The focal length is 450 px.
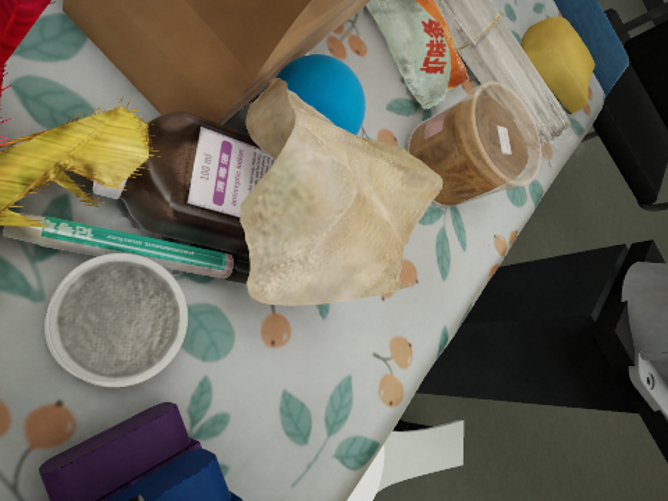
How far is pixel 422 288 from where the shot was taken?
35.5cm

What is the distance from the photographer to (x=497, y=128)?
0.335 meters

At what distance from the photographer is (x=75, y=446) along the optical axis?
0.647 ft

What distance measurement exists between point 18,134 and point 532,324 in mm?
540

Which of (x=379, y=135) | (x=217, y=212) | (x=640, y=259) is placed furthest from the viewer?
(x=640, y=259)

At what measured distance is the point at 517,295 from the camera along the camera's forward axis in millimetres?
615

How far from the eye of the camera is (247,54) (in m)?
0.198

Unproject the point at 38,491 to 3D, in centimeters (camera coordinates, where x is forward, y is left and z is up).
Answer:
(18.8, 13.0, -10.6)

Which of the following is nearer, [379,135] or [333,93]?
[333,93]

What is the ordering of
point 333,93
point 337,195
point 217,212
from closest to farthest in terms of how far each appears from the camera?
point 337,195
point 217,212
point 333,93

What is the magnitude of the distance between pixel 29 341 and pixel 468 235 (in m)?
0.333

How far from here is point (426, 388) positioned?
2.547 ft

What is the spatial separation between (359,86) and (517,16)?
36.7 centimetres

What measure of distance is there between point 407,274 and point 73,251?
230mm

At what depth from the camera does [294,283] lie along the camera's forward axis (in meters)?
0.196

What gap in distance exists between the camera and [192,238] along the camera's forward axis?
0.776 ft

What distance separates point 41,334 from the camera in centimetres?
20.1

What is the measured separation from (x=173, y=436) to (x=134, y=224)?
0.111 meters

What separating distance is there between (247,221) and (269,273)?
0.077 ft

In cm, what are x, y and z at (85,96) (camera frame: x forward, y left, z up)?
(23.4, 13.5, 8.3)

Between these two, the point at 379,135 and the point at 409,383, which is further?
the point at 379,135

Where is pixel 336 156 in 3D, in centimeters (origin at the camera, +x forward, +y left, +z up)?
(18.6, -0.1, 3.9)

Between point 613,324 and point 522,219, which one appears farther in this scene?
point 613,324
